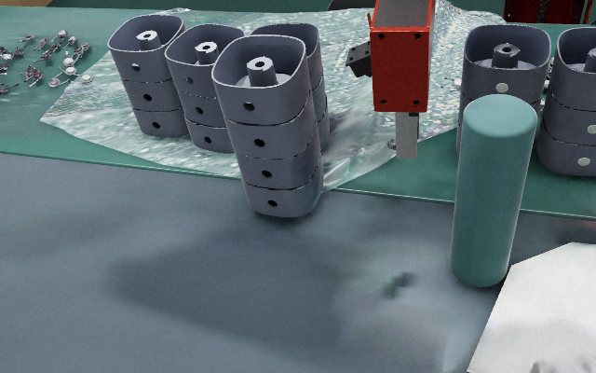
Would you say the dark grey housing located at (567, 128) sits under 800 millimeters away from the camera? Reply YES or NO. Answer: YES
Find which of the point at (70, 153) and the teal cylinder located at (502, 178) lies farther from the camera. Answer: The point at (70, 153)
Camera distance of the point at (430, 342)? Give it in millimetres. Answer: Approximately 511 millimeters
